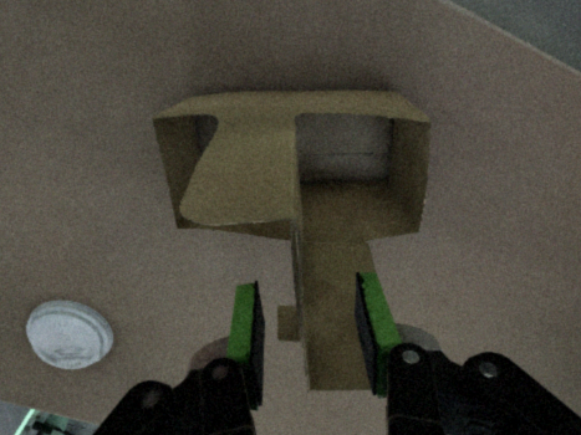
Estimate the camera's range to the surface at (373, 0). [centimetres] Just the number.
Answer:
28.7
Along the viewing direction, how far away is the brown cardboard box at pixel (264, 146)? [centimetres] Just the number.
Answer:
18.8
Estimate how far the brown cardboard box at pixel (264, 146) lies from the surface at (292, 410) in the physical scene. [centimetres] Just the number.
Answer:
41.9
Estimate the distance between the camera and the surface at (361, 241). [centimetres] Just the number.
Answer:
26.9
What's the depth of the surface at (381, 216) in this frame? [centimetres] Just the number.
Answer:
29.8
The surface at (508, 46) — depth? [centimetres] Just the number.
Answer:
30.4
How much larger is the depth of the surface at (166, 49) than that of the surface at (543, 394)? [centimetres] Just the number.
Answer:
20.9
